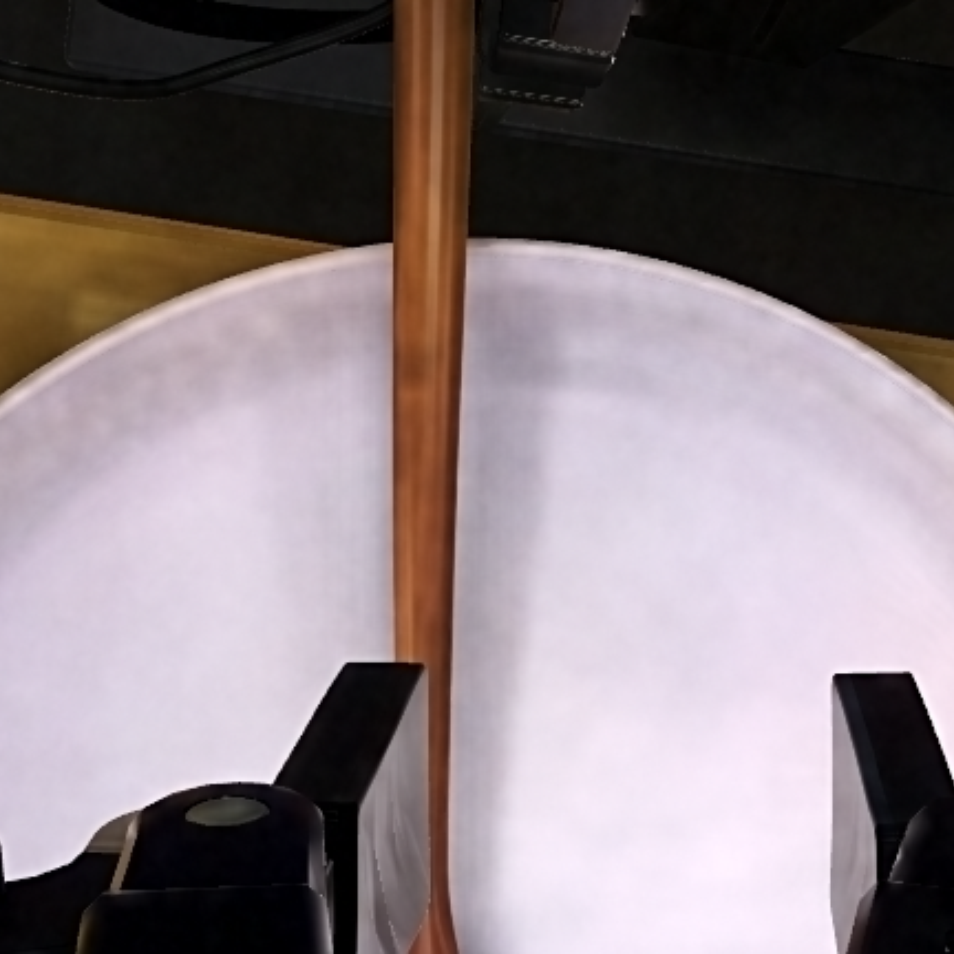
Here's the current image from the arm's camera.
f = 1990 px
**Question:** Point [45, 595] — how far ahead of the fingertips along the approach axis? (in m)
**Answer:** About 0.150 m

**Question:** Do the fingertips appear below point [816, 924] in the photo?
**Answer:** No

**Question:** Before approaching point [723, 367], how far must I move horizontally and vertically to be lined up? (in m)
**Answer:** Right 0.012 m, up 0.012 m

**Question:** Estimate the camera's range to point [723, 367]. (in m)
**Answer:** About 0.337 m

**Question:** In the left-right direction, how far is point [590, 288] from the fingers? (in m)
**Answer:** Left 0.010 m

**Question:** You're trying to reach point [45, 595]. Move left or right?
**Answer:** Left

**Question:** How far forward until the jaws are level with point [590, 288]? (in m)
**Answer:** About 0.163 m

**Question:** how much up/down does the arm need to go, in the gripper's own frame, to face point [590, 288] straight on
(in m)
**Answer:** Up 0.027 m

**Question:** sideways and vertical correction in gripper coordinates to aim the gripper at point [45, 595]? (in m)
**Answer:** Left 0.098 m, down 0.022 m

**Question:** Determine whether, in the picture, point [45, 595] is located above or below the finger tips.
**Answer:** Above

